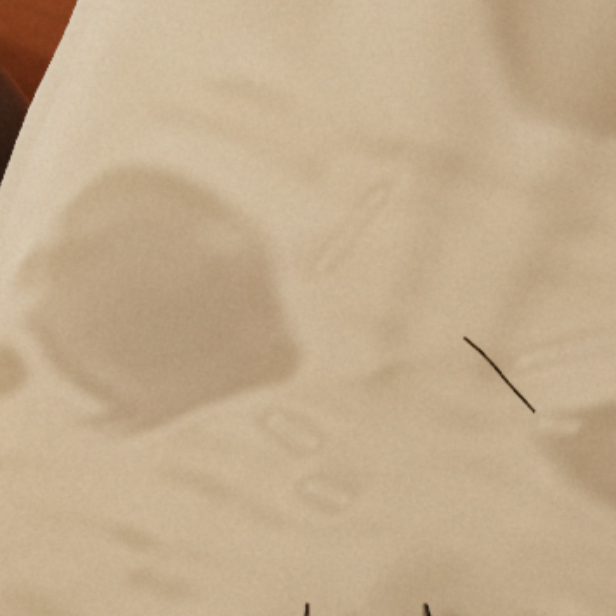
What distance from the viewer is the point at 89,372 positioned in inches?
5.48

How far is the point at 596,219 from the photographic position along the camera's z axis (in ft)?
0.422

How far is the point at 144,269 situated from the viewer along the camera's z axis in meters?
0.134

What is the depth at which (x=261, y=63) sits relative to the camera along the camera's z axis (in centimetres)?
12.5

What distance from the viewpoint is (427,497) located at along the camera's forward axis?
0.142 m

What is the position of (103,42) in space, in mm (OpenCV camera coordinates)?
(-41, -54, 126)

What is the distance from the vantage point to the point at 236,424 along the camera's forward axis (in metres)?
0.140

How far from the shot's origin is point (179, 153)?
129mm

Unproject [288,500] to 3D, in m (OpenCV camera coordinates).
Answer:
(-0.004, 0.042, 0.143)

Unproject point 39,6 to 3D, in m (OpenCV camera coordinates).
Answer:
(-0.176, -0.201, 0.413)

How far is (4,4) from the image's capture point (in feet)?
1.357

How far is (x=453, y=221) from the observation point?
0.130 m
